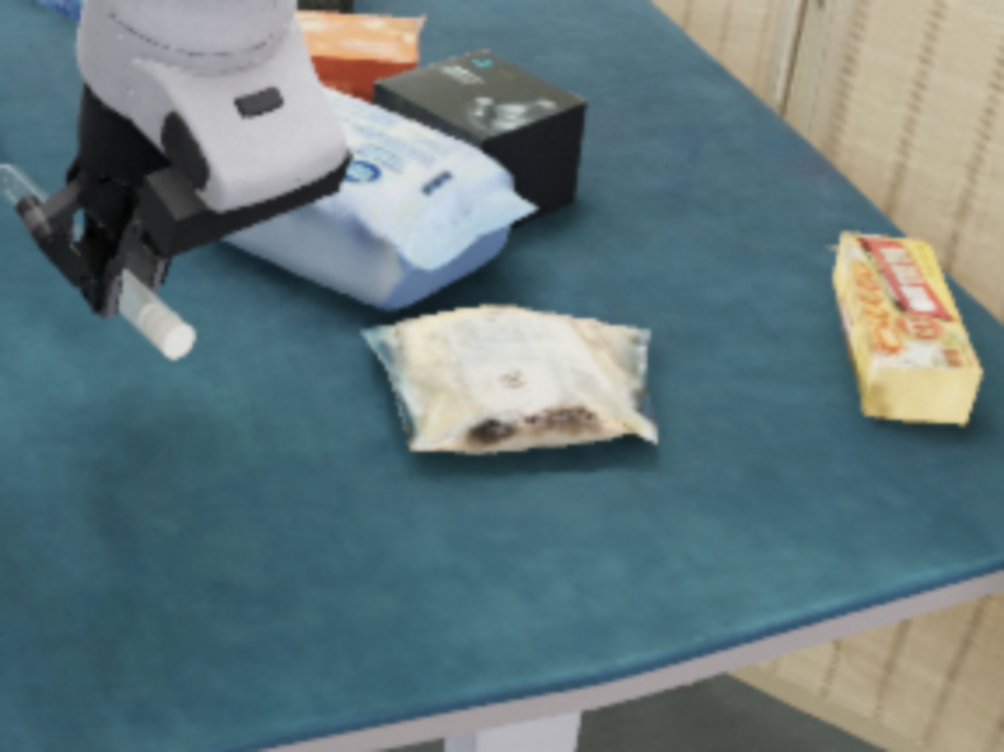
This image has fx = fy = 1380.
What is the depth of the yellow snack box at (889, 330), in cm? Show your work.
Actual span ≈ 7.1 cm
Opposite edges: (845, 342), (958, 312)
Span in pixels = √((958 - 845)² + (342 - 312)²) = 117 px
Distance from the camera = focal length × actual span / span in pixels = 1380 × 7.1 / 117 = 83.7 cm
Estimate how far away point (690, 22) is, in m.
1.721
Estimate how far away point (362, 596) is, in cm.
60.9
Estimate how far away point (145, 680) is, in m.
0.542
